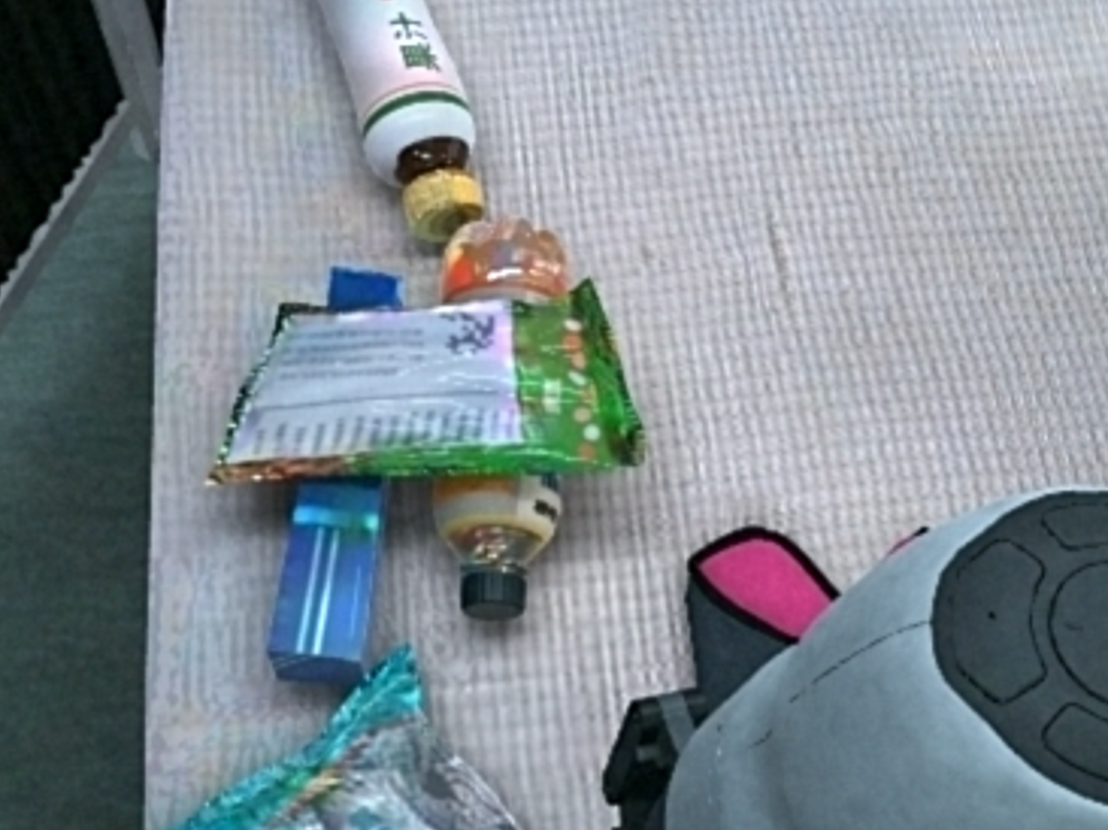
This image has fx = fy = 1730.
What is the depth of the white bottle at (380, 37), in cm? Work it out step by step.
True size ≈ 5.5 cm
Opposite edges: (339, 51), (432, 20)
Apparent size = sqrt((432 - 339)^2 + (51 - 20)^2) = 98 px
Depth = focal length * true size / apparent size = 1730 * 5.5 / 98 = 97.1 cm
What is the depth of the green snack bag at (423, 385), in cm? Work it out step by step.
True size ≈ 18.8 cm
Opposite edges: (236, 399), (623, 372)
Apparent size = sqrt((623 - 236)^2 + (399 - 372)^2) = 388 px
Depth = focal length * true size / apparent size = 1730 * 18.8 / 388 = 83.8 cm
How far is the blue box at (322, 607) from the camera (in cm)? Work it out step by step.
True size ≈ 9.6 cm
Opposite edges: (314, 681), (338, 475)
Apparent size = sqrt((338 - 314)^2 + (681 - 475)^2) = 207 px
Depth = focal length * true size / apparent size = 1730 * 9.6 / 207 = 80.2 cm
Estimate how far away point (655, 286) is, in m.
0.951
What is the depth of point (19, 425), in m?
1.627
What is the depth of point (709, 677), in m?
0.825
